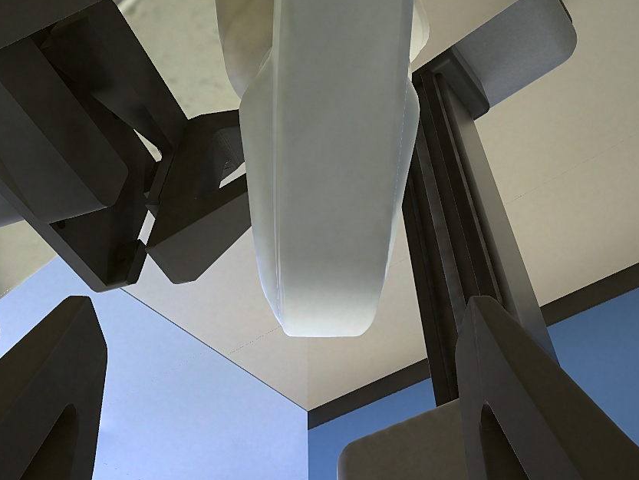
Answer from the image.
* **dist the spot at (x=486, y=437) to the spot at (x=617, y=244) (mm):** 1664
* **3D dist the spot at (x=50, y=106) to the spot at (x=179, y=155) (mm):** 59
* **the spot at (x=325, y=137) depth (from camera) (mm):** 81
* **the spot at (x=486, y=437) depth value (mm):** 87
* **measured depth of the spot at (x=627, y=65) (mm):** 1261
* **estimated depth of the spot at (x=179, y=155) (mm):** 217
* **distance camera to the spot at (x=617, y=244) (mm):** 1592
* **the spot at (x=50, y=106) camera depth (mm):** 163
